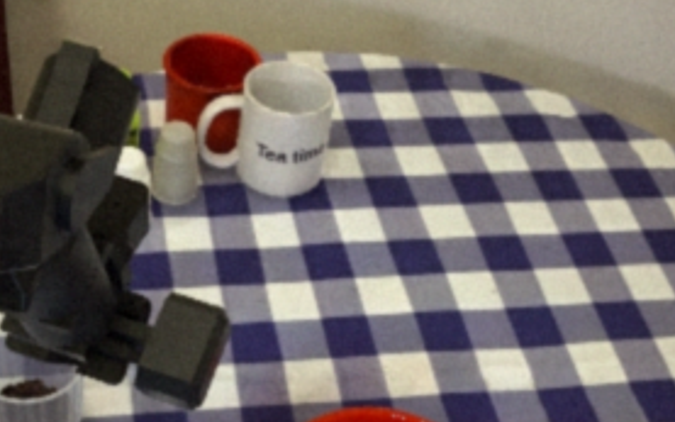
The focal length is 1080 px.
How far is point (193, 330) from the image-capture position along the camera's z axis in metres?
0.619

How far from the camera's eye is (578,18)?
1.288 meters

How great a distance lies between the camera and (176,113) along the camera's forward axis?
3.328ft

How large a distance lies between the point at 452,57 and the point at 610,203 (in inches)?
14.60

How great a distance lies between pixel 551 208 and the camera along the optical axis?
105.2 cm

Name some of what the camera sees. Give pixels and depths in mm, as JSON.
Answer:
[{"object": "white mug", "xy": [288, 169], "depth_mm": 984}]

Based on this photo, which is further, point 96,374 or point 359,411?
point 359,411

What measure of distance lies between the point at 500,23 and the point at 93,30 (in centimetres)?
57.3

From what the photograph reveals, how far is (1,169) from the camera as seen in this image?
44.7 centimetres

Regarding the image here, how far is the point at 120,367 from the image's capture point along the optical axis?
640 millimetres

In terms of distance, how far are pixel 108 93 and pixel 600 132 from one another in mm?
702

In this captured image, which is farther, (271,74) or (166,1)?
(166,1)

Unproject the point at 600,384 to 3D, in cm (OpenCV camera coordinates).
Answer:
(21.3, 14.2, 89.6)

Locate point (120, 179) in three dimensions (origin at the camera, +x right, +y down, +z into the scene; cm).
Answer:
(-13.2, -1.9, 65.1)

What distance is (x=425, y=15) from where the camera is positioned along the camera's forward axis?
4.421 feet

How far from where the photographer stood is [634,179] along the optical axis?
110.4 cm

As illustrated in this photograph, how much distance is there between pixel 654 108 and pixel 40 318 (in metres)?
0.939
